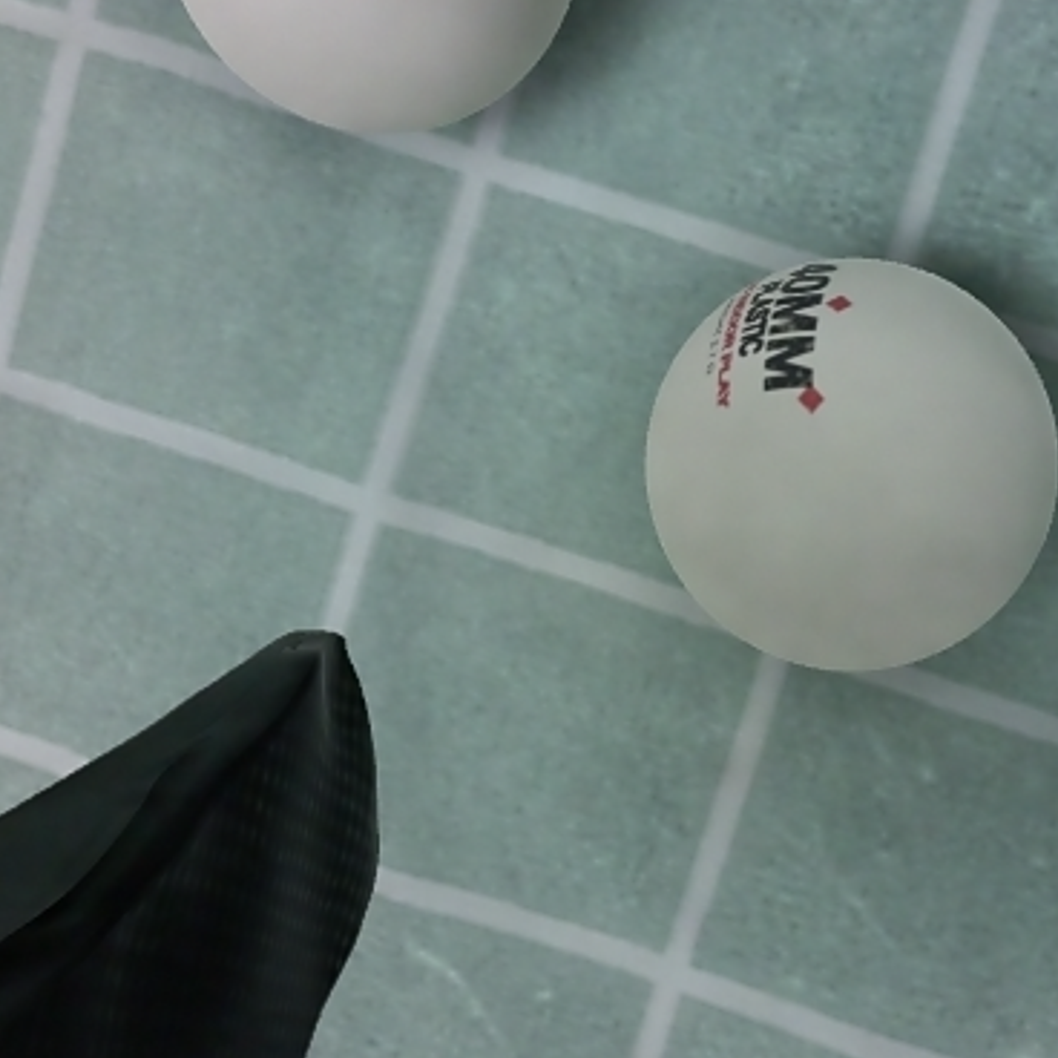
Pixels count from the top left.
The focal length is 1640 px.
open gripper how much for the white table tennis ball near (x=826, y=478)?
[1] 1.8 centimetres
[2] 2.6 centimetres
[3] 5.5 centimetres
[4] 3.8 centimetres
Answer: 4
How far does the camera sit from the white table tennis ball near (x=826, y=478)?
[1] 14.1 centimetres
[2] 7.8 centimetres
Answer: 1
